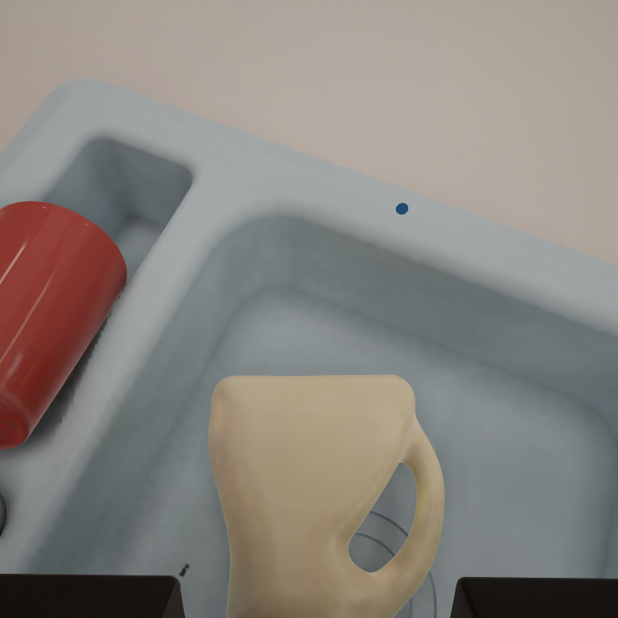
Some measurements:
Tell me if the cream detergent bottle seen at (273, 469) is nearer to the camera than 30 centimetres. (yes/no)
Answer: Yes.
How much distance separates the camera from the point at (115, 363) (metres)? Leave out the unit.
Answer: 0.158
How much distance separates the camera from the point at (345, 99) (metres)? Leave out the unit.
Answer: 0.333
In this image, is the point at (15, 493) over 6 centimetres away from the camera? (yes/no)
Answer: Yes.
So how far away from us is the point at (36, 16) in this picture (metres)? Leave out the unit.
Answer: 0.350
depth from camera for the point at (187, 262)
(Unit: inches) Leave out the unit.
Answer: 6.8
